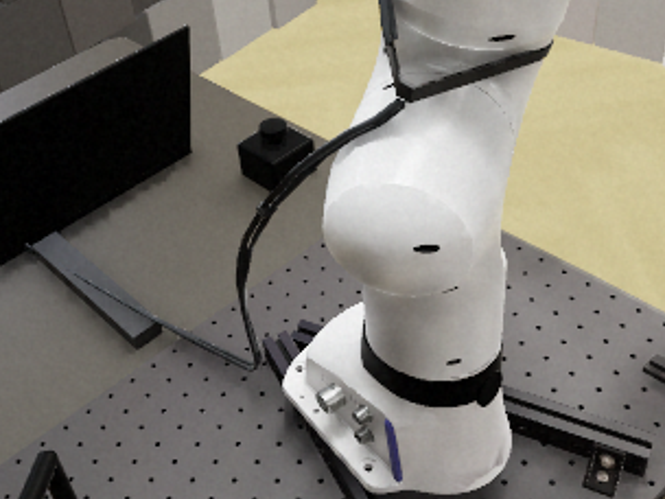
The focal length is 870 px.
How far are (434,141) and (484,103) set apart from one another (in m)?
0.06

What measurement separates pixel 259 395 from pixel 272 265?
0.703 ft

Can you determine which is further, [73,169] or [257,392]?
[73,169]

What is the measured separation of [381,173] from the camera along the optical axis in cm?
52.4

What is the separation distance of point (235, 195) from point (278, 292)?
0.719 ft

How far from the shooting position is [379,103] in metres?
0.58

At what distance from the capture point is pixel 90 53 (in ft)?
5.16

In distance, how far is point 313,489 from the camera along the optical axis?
0.86m

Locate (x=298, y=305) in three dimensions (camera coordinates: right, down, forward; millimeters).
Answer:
(-42, 66, 1044)

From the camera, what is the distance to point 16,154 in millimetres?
1029

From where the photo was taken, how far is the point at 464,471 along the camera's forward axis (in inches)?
30.98

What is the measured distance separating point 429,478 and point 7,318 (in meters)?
0.58

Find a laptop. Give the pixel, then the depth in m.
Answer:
[44,154], 1.067 m

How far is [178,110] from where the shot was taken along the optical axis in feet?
3.99

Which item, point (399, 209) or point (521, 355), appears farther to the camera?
point (521, 355)

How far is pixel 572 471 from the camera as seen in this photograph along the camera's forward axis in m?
0.87

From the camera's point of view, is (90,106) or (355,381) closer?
(355,381)

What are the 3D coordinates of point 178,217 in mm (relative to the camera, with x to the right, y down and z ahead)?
(-215, -44, 1198)
